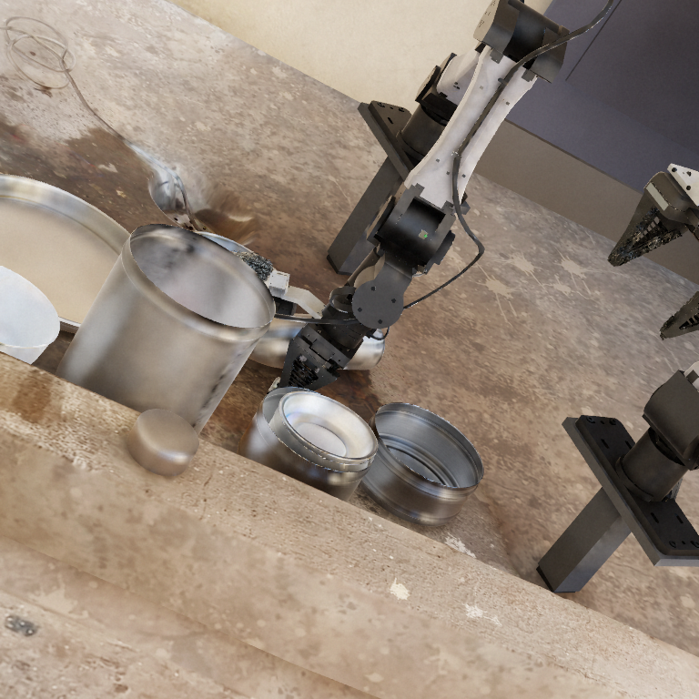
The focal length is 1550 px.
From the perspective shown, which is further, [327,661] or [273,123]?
[273,123]

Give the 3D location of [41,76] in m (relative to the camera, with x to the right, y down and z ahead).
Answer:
(-0.433, -0.383, 2.179)

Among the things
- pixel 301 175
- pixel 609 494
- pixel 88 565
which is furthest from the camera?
pixel 301 175

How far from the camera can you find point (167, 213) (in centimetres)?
220.4

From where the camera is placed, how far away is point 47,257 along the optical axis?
184.2 cm

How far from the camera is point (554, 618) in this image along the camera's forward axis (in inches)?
63.61

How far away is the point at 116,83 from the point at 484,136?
2.530ft

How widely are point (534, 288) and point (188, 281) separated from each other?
34.32 inches

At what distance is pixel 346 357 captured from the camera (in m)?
1.756

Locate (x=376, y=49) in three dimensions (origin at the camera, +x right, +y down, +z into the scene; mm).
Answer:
(45, -498, 2574)

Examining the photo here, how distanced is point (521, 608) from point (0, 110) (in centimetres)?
97.5

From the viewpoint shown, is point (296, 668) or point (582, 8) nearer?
point (296, 668)

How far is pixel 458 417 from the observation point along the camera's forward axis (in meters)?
2.020

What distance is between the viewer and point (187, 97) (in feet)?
7.751

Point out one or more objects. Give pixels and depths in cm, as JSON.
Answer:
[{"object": "stainless steel container", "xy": [435, 485], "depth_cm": 174.2}, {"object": "small steel lid", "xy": [156, 442], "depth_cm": 147.0}]

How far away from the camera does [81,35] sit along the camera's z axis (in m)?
2.327

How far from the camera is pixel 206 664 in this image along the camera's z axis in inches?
58.80

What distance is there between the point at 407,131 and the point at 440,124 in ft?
0.168
